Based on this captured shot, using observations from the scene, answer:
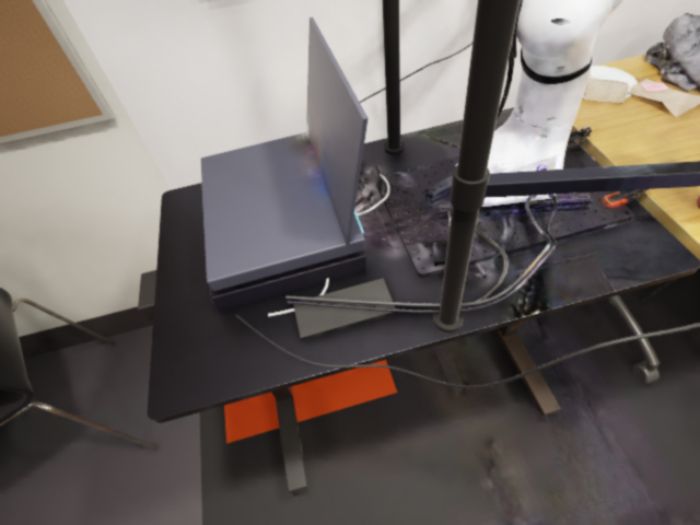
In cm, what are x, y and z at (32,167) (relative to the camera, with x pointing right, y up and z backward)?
(-86.5, 25.8, -112.0)

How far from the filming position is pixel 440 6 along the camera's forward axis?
3.493 ft

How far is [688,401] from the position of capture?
4.391 ft

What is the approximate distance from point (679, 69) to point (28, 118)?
5.511 feet

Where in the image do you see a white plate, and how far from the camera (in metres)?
(602, 73), 1.158 metres

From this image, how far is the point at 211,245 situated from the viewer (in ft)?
2.552

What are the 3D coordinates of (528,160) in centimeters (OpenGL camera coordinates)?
(33.9, 19.4, -78.1)

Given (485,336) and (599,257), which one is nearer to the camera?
(599,257)

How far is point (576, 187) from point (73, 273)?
155.8 cm

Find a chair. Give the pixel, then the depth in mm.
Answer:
(13,404), 1068 mm

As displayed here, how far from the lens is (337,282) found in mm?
810

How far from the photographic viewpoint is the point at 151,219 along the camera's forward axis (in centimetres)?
134.0

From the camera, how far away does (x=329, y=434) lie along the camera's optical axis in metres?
1.386

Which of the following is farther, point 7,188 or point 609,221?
point 7,188

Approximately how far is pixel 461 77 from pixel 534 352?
3.222 ft

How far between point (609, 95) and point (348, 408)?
1.229 metres

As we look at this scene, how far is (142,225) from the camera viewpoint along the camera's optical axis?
1.351 meters

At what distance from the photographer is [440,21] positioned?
109.4 cm

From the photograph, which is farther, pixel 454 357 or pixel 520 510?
pixel 454 357

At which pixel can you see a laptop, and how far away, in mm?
(306, 209), 813 mm

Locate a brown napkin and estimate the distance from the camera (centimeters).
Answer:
(680, 104), 105.4 centimeters
